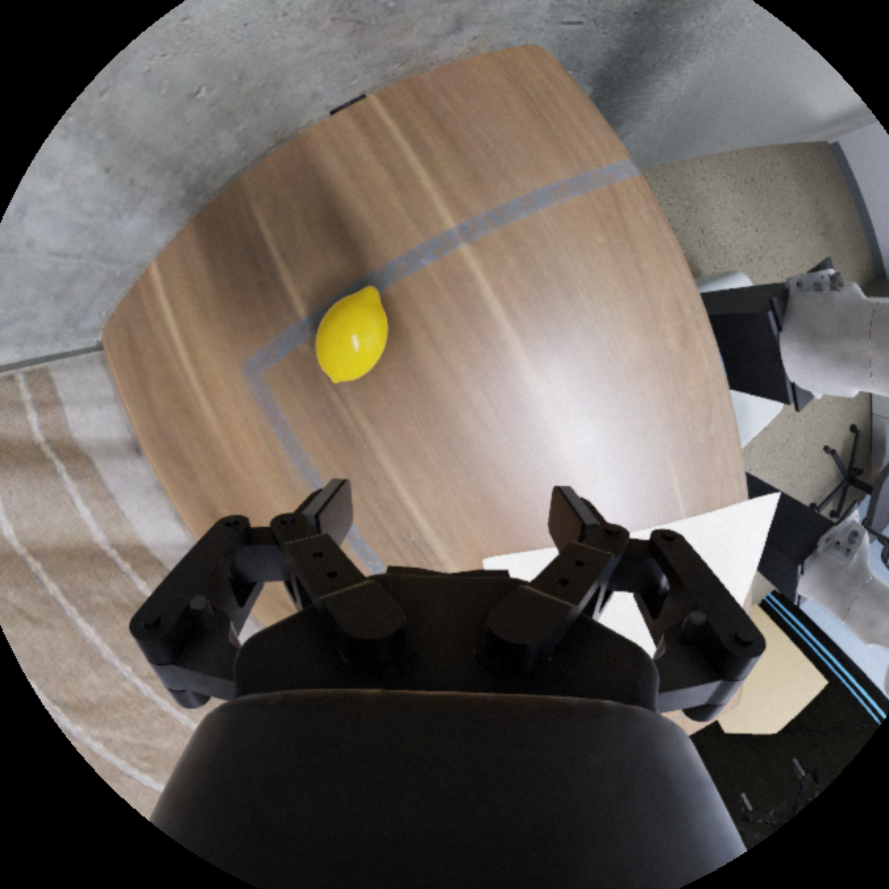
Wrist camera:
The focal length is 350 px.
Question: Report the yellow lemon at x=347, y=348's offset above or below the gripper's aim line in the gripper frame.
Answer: 66 millimeters up

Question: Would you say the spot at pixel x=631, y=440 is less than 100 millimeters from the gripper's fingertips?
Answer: No

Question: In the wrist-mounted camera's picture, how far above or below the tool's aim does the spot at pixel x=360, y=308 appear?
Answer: 99 millimeters up

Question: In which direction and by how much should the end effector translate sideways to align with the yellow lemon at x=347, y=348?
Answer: 86 millimeters left

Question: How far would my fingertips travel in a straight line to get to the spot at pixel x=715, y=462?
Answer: Approx. 383 millimeters

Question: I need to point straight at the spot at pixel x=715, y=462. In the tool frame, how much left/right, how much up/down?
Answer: 324 millimeters right, then 62 millimeters down

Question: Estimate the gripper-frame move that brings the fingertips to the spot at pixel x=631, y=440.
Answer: 191 millimeters right, then 29 millimeters down, then 197 millimeters forward

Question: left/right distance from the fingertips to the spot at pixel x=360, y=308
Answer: 76 millimeters left

